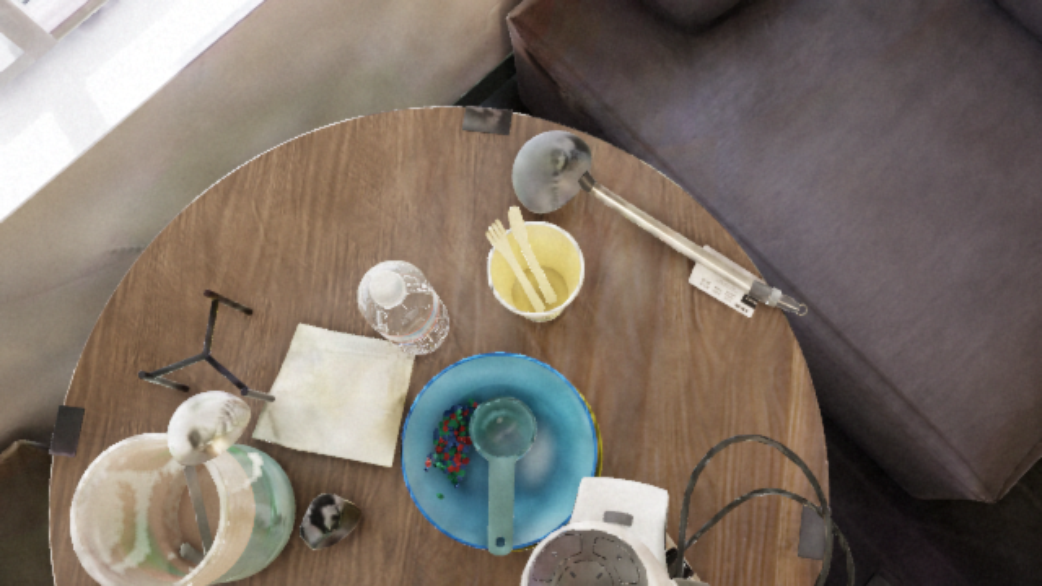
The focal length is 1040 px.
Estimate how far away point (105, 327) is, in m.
1.07
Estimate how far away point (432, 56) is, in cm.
183.5
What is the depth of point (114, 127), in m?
1.32
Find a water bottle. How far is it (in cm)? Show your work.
Position in the image: (422, 308)
Endpoints: (379, 333), (429, 283)
Size in pixels = sqrt((429 - 379)^2 + (333 - 283)^2) = 71 px
Actual size ≈ 6.3 cm
Depth = focal length * actual size / size in pixels = 1040 * 6.3 / 71 = 92.3 cm
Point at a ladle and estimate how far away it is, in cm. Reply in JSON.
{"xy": [546, 161], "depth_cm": 100.4}
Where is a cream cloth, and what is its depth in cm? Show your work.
Position in the image: (359, 393)
Endpoints: (275, 381), (403, 408)
Size in pixels = sqrt((403 - 275)^2 + (408 - 381)^2) = 131 px
Actual size ≈ 12.8 cm
Depth = focal length * actual size / size in pixels = 1040 * 12.8 / 131 = 101.6 cm
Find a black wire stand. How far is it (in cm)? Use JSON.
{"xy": [209, 358], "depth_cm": 95.9}
